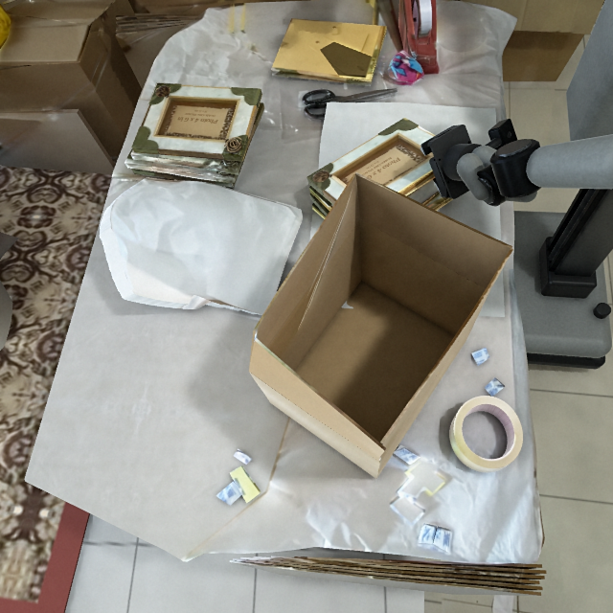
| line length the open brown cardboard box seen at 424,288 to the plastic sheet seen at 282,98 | 2.0 feet |
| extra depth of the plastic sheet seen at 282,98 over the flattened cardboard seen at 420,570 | 1.4 feet |
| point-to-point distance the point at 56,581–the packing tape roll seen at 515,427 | 3.8 feet |
